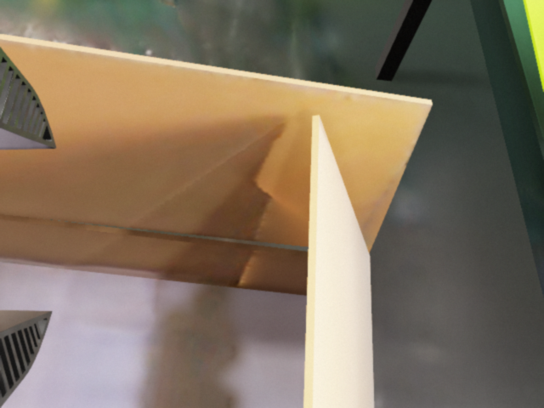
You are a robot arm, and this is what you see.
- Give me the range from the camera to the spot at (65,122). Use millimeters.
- ~356 mm
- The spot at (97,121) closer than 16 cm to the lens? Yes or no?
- no
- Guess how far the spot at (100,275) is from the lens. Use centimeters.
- ~52 cm
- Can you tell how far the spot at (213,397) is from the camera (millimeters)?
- ~480 mm
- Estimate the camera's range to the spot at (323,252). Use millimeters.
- ~301 mm
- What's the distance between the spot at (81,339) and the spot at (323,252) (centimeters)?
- ~28 cm
